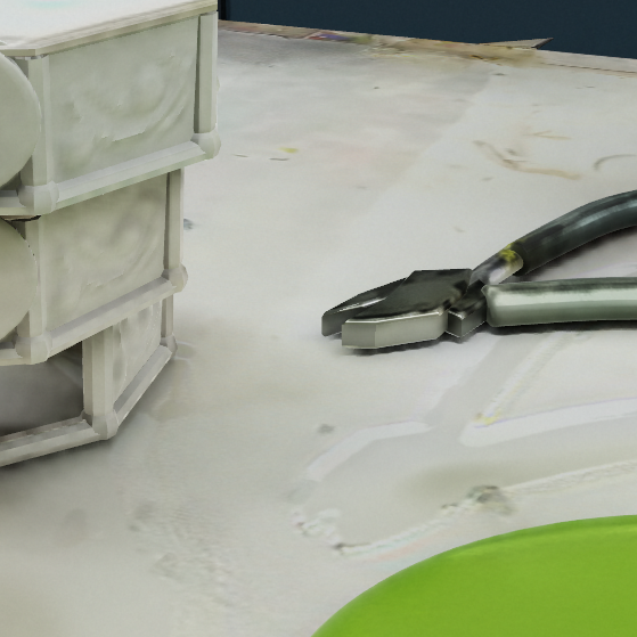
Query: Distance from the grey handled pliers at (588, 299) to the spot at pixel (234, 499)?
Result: 0.128 m
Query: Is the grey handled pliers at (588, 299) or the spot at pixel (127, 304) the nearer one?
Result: The spot at pixel (127, 304)
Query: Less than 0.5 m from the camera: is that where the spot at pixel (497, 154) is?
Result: No
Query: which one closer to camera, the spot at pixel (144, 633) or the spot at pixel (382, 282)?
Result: The spot at pixel (144, 633)
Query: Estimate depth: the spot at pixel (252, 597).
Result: 0.364 m
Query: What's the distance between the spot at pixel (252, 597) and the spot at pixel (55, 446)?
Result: 0.075 m
